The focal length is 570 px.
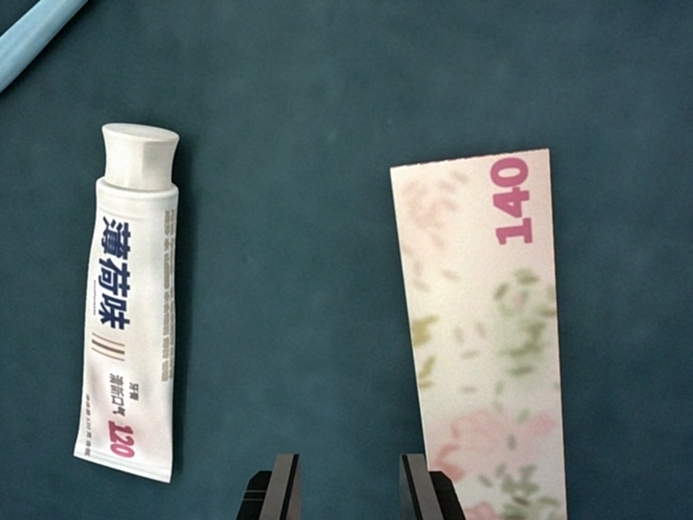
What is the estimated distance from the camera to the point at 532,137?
0.24 meters

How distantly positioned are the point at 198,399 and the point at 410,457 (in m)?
0.16

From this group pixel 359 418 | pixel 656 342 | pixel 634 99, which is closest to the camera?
pixel 634 99

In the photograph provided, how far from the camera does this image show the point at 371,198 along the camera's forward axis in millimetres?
256

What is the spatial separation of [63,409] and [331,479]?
0.15 m

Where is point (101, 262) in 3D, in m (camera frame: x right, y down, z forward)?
(-0.108, 0.001, 0.249)

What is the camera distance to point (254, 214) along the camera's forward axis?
265 millimetres

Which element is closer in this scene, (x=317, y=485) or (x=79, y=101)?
(x=79, y=101)

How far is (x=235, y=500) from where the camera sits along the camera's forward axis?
0.31m

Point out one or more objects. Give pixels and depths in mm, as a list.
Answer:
- white toothpaste tube [130, 279]: 248 mm

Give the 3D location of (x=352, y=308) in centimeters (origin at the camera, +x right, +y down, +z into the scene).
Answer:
(0.3, 2.3, 27.1)

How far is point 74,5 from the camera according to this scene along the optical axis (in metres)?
0.24

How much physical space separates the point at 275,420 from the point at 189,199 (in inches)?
4.72

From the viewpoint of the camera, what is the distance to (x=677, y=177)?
9.34 inches

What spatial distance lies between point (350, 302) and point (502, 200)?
0.09 metres

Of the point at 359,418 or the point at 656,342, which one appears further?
the point at 359,418

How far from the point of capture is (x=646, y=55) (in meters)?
0.23

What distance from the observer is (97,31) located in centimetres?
25.3
